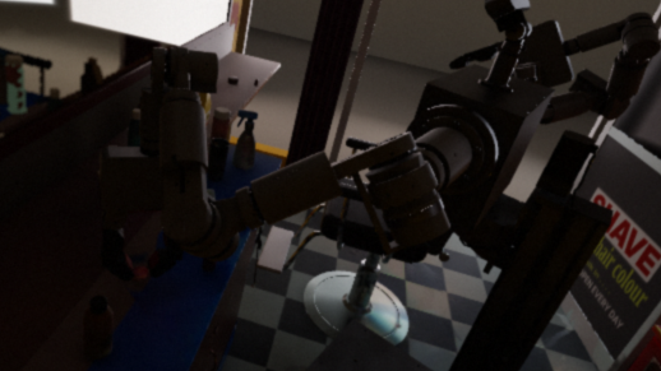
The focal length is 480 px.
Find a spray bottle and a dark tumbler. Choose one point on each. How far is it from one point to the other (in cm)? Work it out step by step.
Spray bottle: at (246, 138), depth ≈ 151.0 cm
Dark tumbler: at (213, 174), depth ≈ 143.9 cm
Offset in the image plane ≈ 14.8 cm
Depth offset = 151.0 - 143.9 = 7.1 cm
Distance = √(offset in the image plane² + depth offset²) = √(14.8² + 7.1²) = 16.4 cm
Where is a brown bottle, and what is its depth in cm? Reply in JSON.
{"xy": [95, 325], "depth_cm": 80.4}
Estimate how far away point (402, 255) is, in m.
1.932
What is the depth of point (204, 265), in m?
1.087
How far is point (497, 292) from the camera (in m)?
1.020
